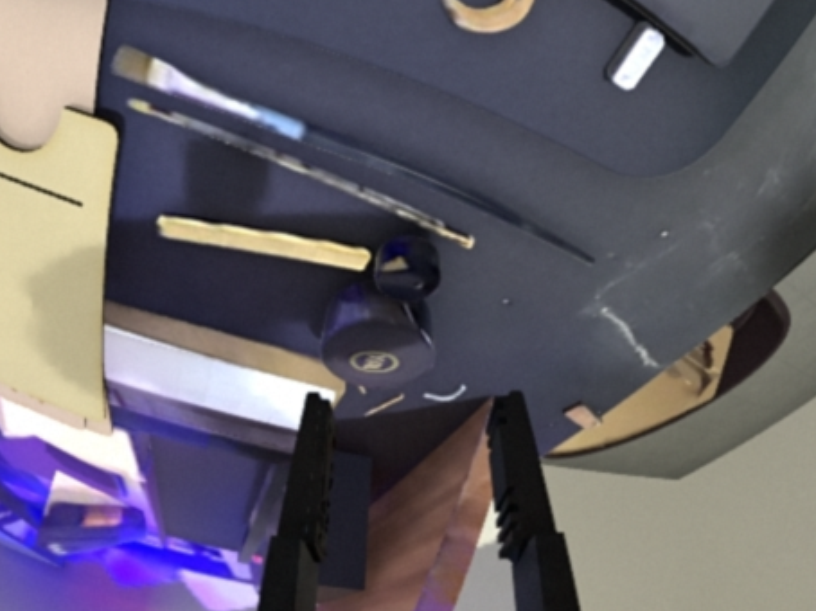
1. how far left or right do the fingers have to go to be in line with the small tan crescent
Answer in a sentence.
Compared with the fingertips, the small tan crescent sits off to the side by 24 mm right.
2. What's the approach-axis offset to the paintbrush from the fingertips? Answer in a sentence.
To be level with the paintbrush, the gripper must still advance 86 mm.
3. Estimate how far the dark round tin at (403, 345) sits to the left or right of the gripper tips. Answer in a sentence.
The side offset from the fingertips to the dark round tin works out to 2 mm left.
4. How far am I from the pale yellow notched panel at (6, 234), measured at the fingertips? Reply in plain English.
Straight-line range from the fingertips to the pale yellow notched panel at (6, 234): 196 mm.
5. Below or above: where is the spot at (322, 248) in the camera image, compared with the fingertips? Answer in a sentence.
The spot at (322, 248) appears above the fingertips in the camera image.
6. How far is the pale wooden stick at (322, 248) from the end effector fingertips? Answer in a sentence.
The straight-line distance between the gripper tips and the pale wooden stick is 100 mm.
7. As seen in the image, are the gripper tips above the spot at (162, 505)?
Yes.
